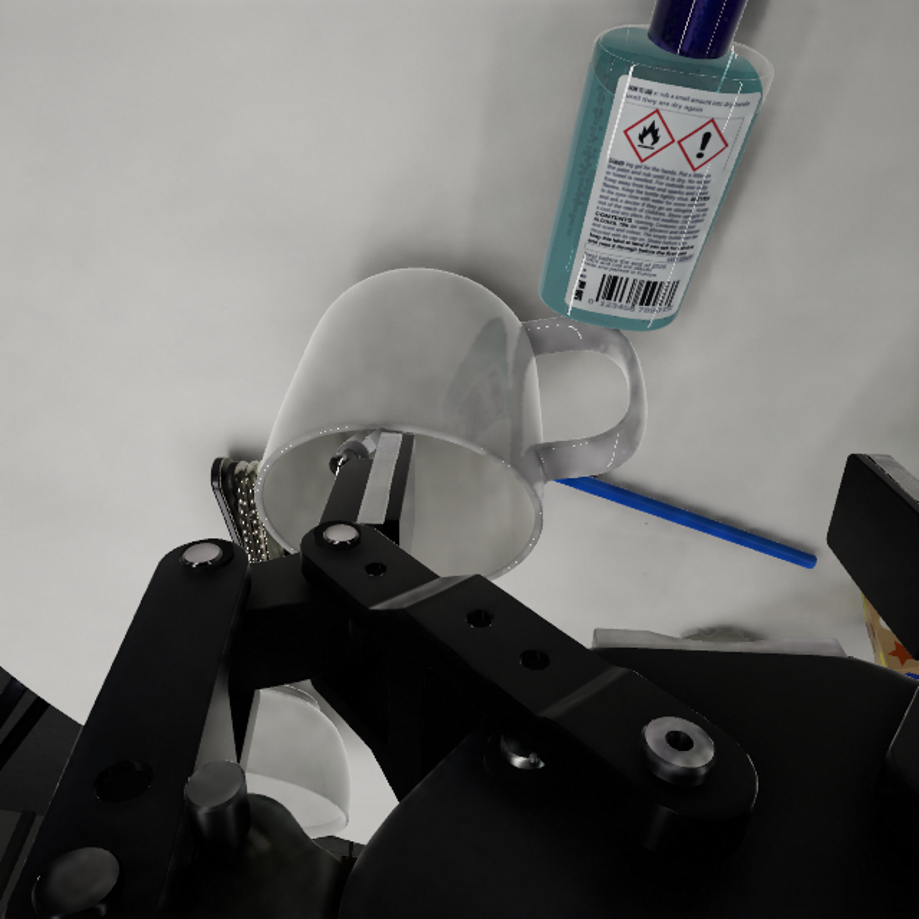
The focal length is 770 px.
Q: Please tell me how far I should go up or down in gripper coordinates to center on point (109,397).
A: down 57 millimeters
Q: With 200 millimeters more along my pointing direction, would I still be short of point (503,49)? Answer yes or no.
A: no
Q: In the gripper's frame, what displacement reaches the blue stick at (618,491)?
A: right 40 millimeters; down 102 millimeters; forward 174 millimeters
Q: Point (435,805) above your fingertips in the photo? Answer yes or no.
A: no
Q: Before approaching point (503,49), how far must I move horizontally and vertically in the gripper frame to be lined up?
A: left 22 millimeters; up 83 millimeters
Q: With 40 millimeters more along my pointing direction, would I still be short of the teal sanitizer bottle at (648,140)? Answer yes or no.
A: yes
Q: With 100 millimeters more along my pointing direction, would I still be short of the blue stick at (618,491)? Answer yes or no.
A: yes
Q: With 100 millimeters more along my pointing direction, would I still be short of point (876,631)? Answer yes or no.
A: yes
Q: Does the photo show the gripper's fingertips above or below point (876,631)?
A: above
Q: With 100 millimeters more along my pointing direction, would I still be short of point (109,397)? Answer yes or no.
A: yes
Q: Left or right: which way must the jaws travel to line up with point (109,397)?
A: left
